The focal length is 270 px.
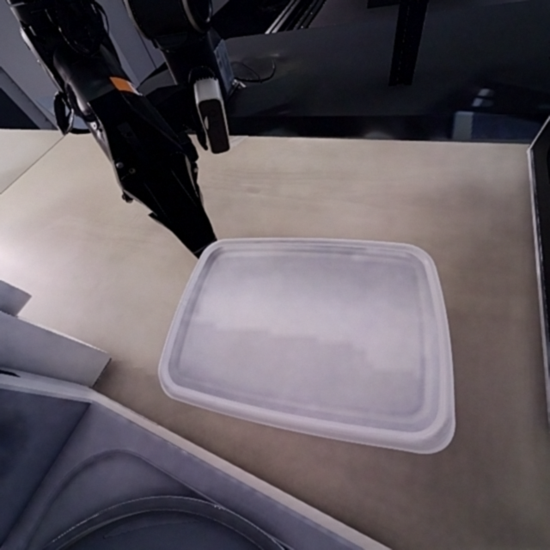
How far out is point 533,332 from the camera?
0.688 feet

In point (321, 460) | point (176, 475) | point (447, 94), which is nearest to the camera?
point (176, 475)

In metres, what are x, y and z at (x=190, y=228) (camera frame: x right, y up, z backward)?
(-0.067, 0.037, -0.214)

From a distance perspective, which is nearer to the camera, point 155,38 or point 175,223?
point 175,223

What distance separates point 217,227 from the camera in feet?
1.119

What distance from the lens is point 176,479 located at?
16.3 centimetres

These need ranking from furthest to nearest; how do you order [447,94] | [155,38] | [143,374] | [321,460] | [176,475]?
[155,38]
[447,94]
[143,374]
[321,460]
[176,475]

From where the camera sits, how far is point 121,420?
0.186m

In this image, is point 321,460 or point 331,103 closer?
point 321,460

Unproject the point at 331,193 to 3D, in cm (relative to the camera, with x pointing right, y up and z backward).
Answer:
(6.9, 10.0, -33.1)

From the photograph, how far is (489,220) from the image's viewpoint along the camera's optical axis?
26.8 cm

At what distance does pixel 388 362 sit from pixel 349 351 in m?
0.023

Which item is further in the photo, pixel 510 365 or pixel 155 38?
pixel 155 38

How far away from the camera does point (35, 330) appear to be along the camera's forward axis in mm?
191

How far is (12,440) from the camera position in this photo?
0.520ft

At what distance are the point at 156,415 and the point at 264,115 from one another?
41.3cm

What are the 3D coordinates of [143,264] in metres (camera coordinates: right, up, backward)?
(-0.164, 0.013, -0.334)

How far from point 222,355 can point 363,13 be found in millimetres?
804

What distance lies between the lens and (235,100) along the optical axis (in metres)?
0.452

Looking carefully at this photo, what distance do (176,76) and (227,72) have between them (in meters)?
0.083

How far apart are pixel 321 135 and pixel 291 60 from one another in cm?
20.4

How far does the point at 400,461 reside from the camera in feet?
0.609

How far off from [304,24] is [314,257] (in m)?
0.719
